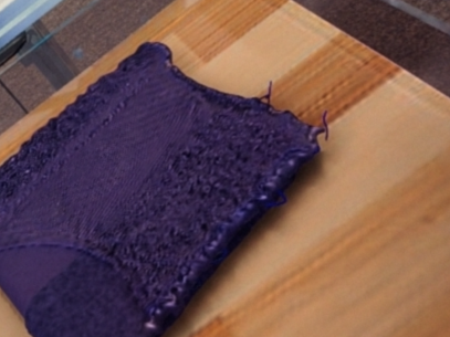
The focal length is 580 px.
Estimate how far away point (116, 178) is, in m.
0.193
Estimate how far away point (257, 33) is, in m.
0.215
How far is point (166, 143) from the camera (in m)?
0.192
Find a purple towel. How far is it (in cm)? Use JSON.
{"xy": [97, 235], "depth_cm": 18.1}
